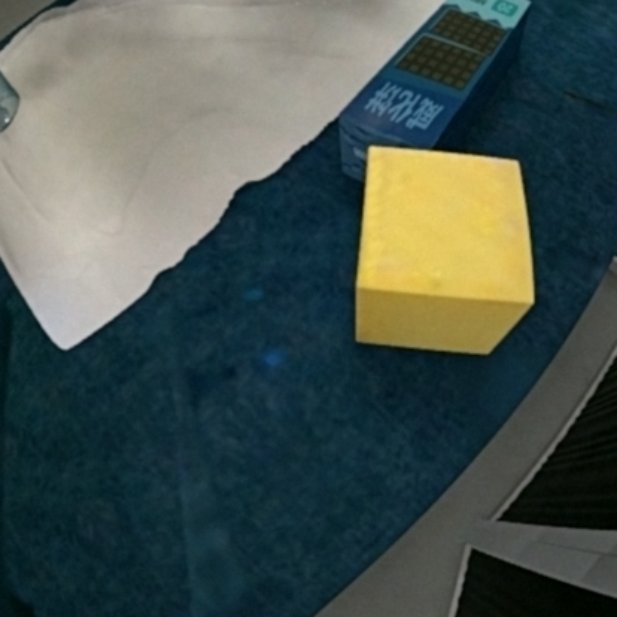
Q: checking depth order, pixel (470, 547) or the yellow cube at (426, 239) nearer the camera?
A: the yellow cube at (426, 239)
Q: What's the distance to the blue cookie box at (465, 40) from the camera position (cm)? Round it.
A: approx. 25 centimeters
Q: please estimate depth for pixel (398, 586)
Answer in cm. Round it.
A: approx. 79 centimeters
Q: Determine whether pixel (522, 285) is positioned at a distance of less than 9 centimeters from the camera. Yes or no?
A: no
